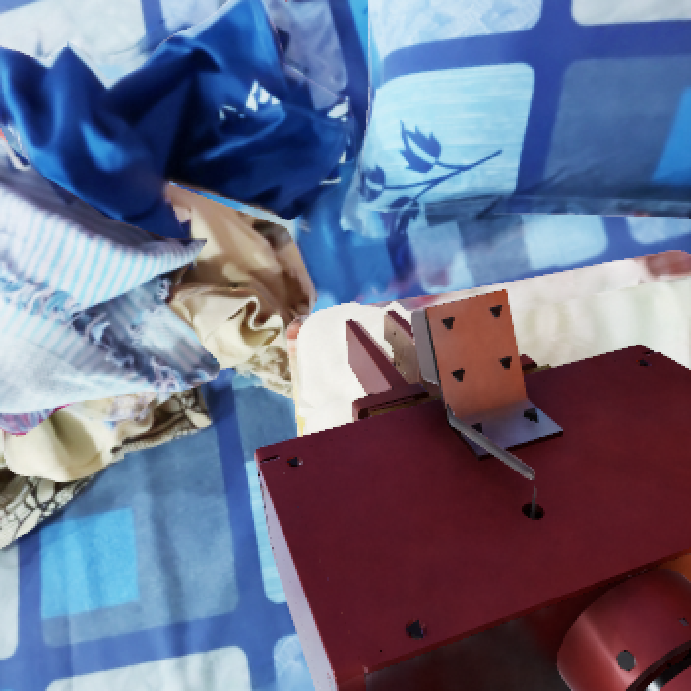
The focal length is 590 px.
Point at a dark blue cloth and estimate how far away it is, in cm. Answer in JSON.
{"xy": [174, 105], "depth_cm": 60.2}
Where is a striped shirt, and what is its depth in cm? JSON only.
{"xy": [2, 300], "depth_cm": 46.9}
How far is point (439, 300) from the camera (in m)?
0.516
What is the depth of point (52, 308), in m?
0.485
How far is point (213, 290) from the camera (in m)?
0.541
